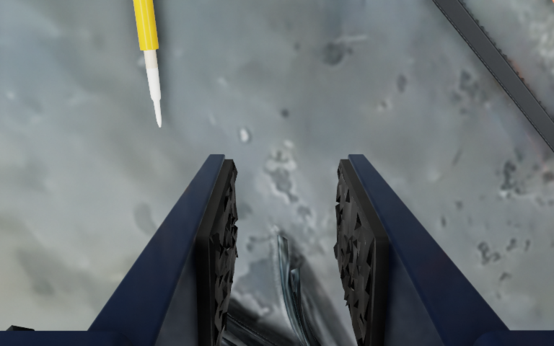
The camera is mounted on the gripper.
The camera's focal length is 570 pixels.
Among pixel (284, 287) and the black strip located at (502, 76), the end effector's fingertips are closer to pixel (284, 287).
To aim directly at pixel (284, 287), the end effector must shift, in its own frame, down.
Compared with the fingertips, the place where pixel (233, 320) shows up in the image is lower.
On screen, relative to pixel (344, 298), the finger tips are higher.
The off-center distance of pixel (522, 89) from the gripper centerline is 87 mm right.
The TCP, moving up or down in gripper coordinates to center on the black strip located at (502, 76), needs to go 24 mm up.
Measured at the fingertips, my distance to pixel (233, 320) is 94 mm.
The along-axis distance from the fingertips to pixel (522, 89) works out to 79 mm.
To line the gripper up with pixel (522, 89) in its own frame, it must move 19 mm up.
